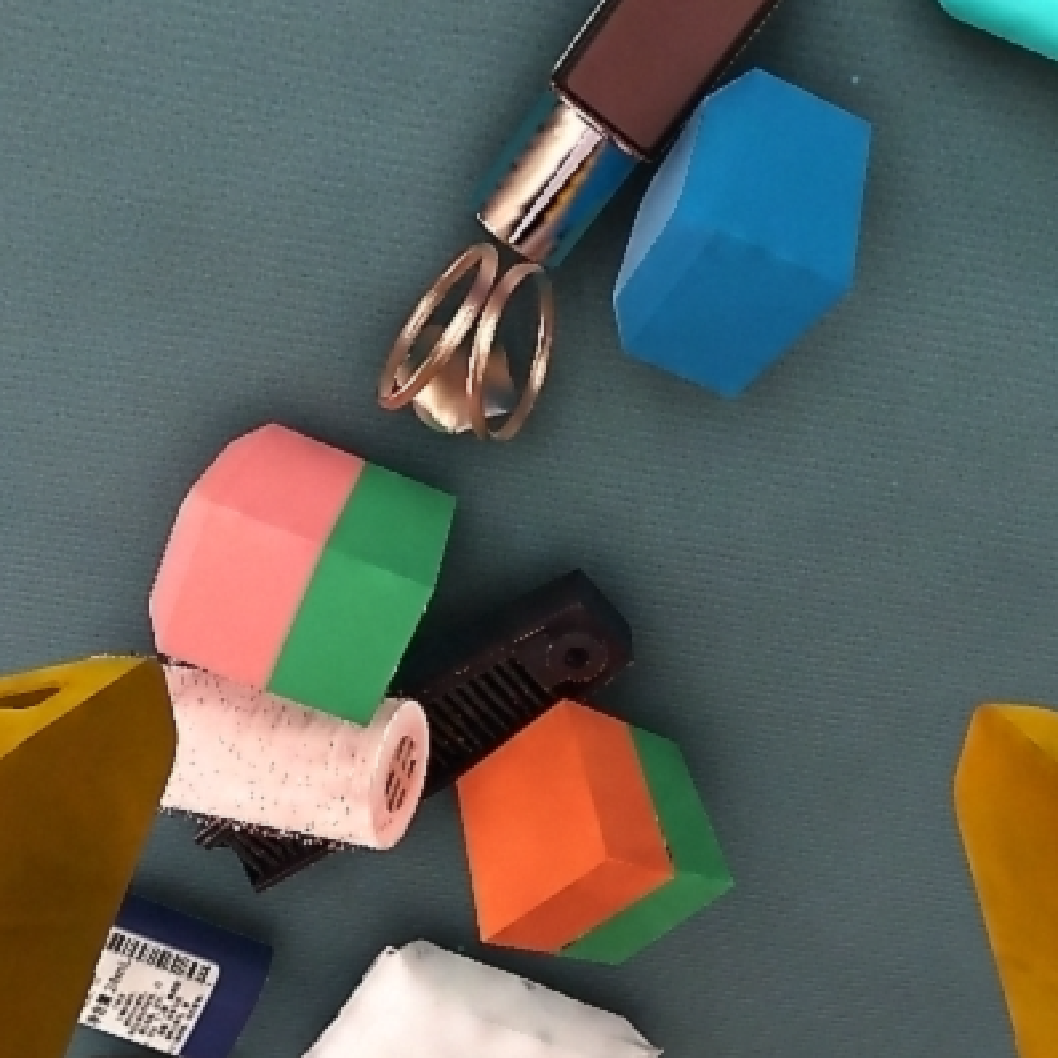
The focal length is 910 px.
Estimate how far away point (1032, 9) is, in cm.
12.6
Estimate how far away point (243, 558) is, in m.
0.15
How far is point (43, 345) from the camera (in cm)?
17.0
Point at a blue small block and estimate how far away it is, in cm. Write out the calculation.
Position in the image: (766, 275)
Edges: (681, 375), (819, 98)
Span in pixels = sqrt((819 - 681)^2 + (375 - 98)^2) = 309 px
True span ≈ 4.4 cm
Distance from the camera = focal length * true span / span in pixels = 910 * 4.4 / 309 = 13.0 cm
